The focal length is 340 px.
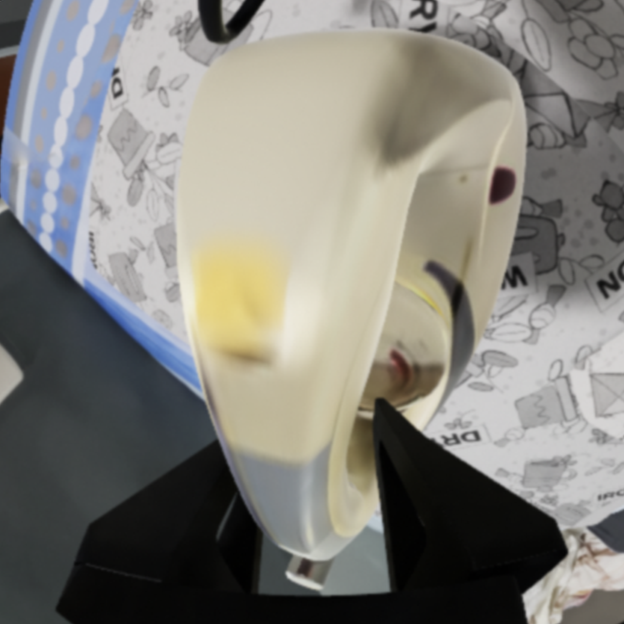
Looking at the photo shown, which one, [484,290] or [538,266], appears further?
[538,266]

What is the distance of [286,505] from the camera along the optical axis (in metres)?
0.064

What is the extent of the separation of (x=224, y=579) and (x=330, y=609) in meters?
0.036

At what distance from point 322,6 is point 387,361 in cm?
18.5

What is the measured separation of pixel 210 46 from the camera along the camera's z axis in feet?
0.538

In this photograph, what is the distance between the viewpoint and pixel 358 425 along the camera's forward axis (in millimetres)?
142

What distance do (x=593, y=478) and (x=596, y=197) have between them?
0.814ft

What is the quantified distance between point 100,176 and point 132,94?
8.2cm

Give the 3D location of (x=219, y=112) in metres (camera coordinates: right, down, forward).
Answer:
(-0.013, -0.029, 0.043)

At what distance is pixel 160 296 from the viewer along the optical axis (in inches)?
11.59

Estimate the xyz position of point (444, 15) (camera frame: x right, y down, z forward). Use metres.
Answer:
(0.061, -0.151, 0.118)

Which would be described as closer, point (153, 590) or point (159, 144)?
point (153, 590)

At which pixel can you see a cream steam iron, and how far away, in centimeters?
(372, 144), 4.1 centimeters

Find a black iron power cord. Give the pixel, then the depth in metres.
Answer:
(231, 30), 0.078 metres

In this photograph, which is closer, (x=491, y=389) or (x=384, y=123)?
(x=384, y=123)

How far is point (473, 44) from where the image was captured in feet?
0.398

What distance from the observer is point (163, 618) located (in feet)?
0.096

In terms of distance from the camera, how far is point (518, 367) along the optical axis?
0.198m

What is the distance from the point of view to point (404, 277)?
101 millimetres
